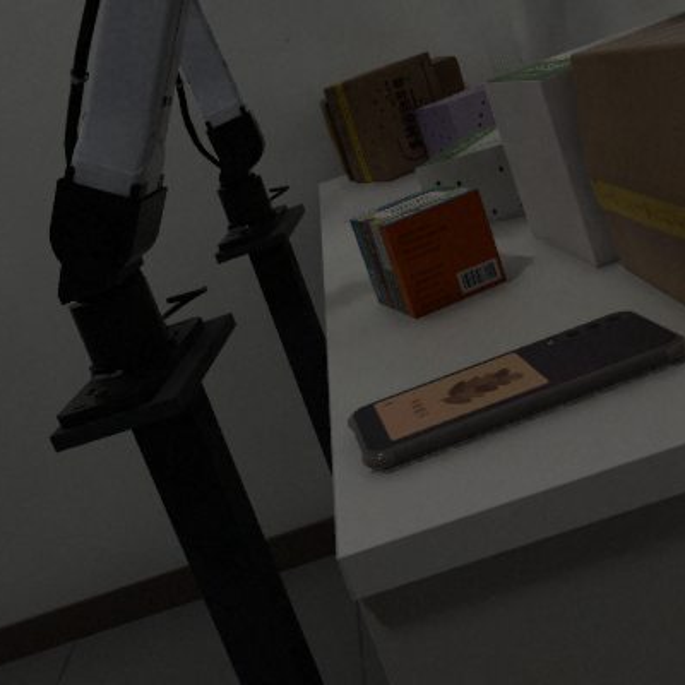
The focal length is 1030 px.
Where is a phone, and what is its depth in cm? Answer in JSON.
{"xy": [495, 386], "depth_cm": 52.1}
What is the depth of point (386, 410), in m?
0.544
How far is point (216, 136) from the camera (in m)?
1.326
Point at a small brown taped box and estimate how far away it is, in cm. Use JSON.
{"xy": [372, 101], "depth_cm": 151.3}
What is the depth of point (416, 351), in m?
0.665
